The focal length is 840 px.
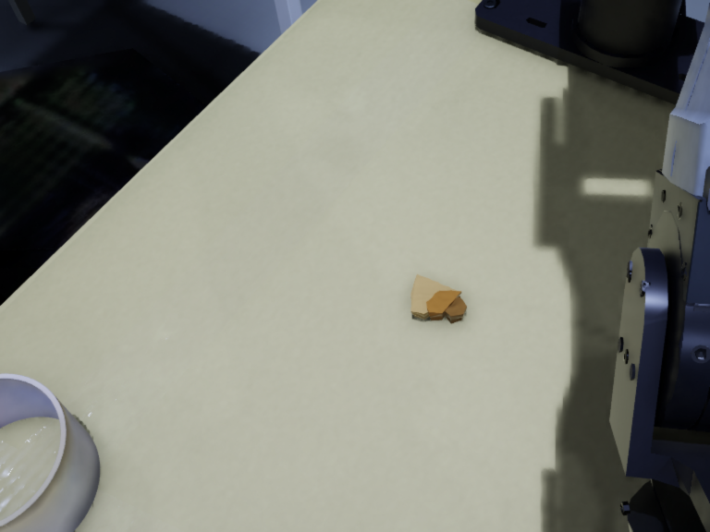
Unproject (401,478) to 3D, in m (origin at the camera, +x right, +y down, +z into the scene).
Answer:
(0.024, 0.107, 0.423)

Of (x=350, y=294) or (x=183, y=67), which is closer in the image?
(x=350, y=294)

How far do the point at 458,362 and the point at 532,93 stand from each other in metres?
0.209

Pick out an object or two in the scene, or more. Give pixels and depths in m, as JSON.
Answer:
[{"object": "pale hollow cylinder", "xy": [76, 464], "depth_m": 0.409}, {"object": "brown angular chunks", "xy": [425, 300], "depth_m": 0.471}]

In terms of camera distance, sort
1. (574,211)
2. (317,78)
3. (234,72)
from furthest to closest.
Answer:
1. (234,72)
2. (317,78)
3. (574,211)

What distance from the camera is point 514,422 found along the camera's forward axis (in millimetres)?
434

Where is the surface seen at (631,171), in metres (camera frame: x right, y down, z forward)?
(0.171, -0.059, 0.519)

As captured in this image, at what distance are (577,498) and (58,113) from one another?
1.573 metres

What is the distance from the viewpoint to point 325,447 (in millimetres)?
436

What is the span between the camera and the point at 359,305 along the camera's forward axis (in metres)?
0.483

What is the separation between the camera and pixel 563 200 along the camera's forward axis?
51.1 cm

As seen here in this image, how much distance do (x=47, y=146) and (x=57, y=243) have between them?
0.837 ft

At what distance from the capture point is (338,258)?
50.2 centimetres

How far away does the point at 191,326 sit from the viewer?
1.591 ft

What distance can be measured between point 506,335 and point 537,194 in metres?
0.102

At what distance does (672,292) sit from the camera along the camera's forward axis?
0.667ft

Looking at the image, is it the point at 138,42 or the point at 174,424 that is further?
the point at 138,42

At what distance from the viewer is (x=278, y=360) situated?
0.467 meters
